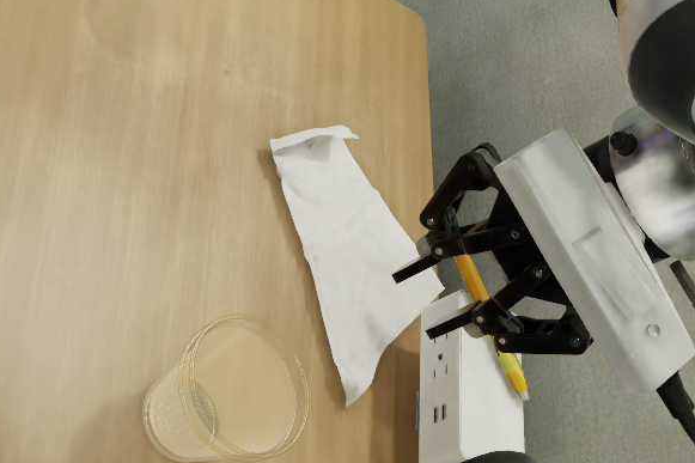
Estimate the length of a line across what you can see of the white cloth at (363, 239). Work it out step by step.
Actual span ≈ 18.3 cm
Opposite edges: (330, 126), (393, 340)
Span in the image = √((393 - 330)² + (340 - 126)²) = 223 px
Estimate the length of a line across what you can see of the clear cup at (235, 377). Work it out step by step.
Actual span ≈ 9.2 cm
Opposite edges: (196, 338), (297, 439)
Span in the image = √((297 - 196)² + (439 - 338)²) = 143 px
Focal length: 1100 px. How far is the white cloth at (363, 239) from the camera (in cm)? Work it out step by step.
Distance = focal length × actual span / span in the image = 1100 × 18.3 / 223 = 90.3 cm
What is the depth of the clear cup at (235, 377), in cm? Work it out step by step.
Distance = focal length × actual span / span in the image = 1100 × 9.2 / 143 = 70.8 cm
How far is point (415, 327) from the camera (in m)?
0.930
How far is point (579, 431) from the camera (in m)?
0.914
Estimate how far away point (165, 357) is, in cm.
75.3
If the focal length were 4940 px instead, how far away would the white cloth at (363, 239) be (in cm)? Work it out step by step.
Distance = focal length × actual span / span in the image = 4940 × 18.3 / 223 = 405.4 cm
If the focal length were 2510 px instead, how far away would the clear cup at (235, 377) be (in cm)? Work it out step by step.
Distance = focal length × actual span / span in the image = 2510 × 9.2 / 143 = 161.5 cm
